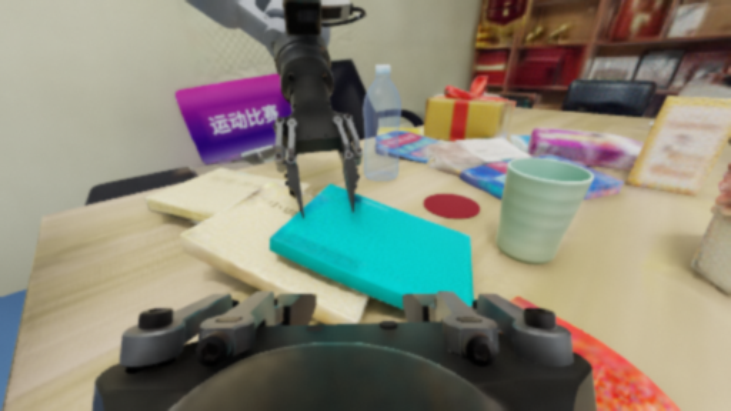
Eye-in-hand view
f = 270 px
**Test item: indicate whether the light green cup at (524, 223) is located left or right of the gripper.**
Confirmed: right.

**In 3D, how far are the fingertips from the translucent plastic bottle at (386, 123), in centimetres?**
Close to 40.1 centimetres.

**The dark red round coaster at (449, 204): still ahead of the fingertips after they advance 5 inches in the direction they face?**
yes

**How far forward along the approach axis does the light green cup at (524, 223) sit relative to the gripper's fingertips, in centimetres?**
12.7 centimetres from the fingertips.

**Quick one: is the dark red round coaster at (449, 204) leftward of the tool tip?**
no

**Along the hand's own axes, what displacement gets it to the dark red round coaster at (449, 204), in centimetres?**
It's 14.4 centimetres to the right, 9.7 centimetres up and 28.2 centimetres forward.

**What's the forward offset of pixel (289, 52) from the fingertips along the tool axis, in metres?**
0.145 metres or so.

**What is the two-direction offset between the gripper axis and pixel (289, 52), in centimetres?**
In the end effector's frame, pointing the fingers straight at pixel (289, 52) calls for a shift of 9.3 centimetres to the left and 27.4 centimetres up.

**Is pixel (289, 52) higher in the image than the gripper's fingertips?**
Yes.

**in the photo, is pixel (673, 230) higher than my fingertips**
Yes.

